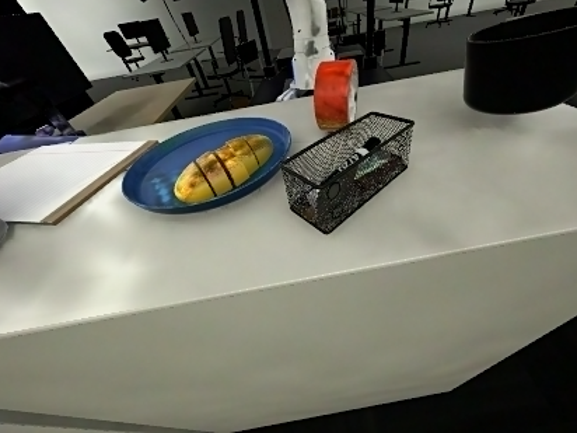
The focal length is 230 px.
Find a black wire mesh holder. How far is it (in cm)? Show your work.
Position in the image: (395, 174)
Edge pixels: (291, 210), (400, 117)
Size in the image = √((400 − 291)² + (210 − 117)²) = 143 px
Actual size ≈ 16.5 cm
Depth = focal length × actual size / size in the image = 230 × 16.5 / 143 = 26.5 cm
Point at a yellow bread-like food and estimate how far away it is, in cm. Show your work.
Position in the image: (240, 159)
Edge pixels: (175, 194), (271, 143)
Size in the image = √((271 − 175)² + (194 − 143)²) = 109 px
Actual size ≈ 14.5 cm
Depth = focal length × actual size / size in the image = 230 × 14.5 / 109 = 30.6 cm
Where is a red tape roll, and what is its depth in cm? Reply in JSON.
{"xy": [338, 98], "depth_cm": 31.7}
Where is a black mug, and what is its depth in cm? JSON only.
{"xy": [531, 53], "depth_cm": 23.5}
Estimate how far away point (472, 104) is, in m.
0.305
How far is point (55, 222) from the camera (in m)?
0.297
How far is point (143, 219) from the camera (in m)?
0.285
